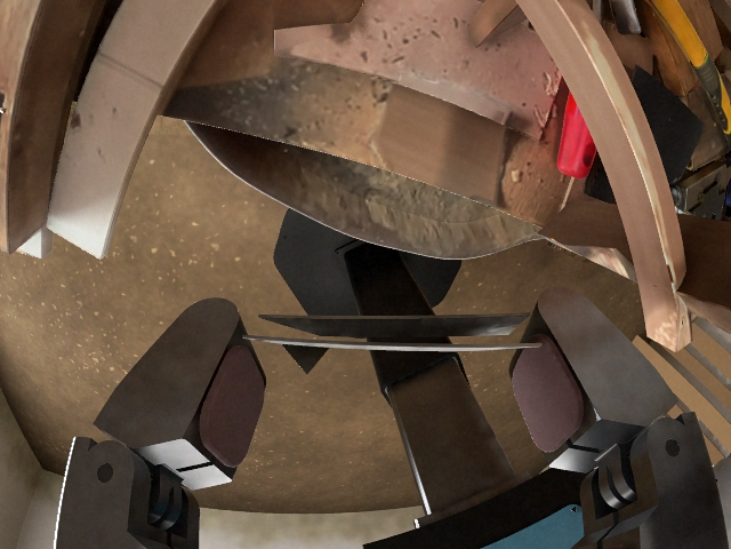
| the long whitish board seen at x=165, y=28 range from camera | 135 millimetres |
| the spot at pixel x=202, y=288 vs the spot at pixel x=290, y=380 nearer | the spot at pixel x=202, y=288 |
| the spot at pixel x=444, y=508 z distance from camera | 334 millimetres |
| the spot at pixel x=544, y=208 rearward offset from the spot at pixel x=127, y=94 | 97 millimetres |
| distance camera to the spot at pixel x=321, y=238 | 961 millimetres |
